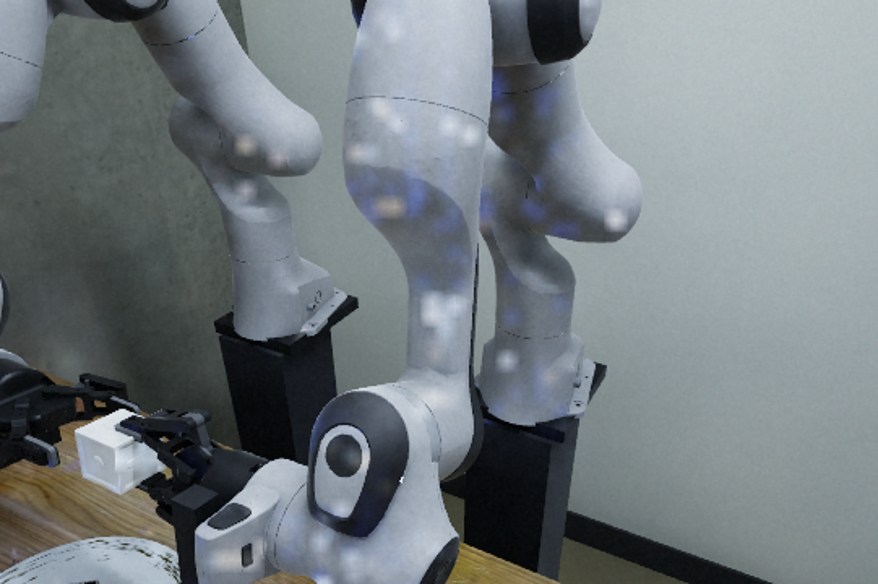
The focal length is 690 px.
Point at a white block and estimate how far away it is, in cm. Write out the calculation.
Location: (104, 458)
Endpoints: (95, 421), (134, 488)
Size in pixels = √((134 - 95)² + (488 - 421)²) = 78 px
Real size ≈ 7.3 cm
Distance from the camera = focal length × real size / size in pixels = 690 × 7.3 / 78 = 64.6 cm
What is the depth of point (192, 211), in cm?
167.1
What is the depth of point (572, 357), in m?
1.02
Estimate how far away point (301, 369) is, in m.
1.26
